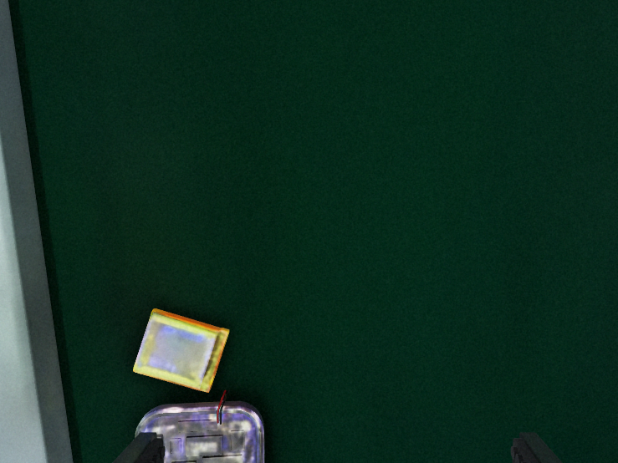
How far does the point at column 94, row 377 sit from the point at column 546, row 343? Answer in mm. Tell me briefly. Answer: The distance is about 190 mm.
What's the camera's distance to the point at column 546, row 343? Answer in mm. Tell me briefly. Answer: It's about 227 mm away.
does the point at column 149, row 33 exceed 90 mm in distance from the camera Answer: Yep.
